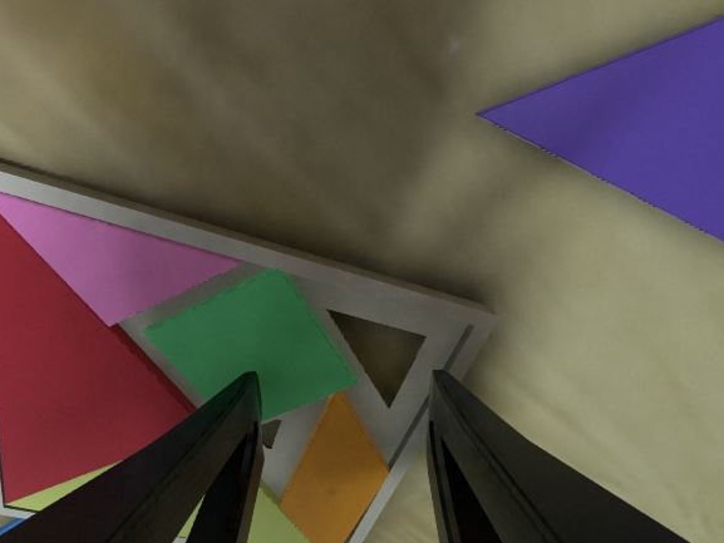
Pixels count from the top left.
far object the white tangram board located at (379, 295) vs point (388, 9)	the white tangram board located at (379, 295)
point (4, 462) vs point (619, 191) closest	point (619, 191)
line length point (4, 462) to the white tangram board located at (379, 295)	5.1 inches
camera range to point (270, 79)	2.8 inches
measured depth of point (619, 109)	2.9 inches
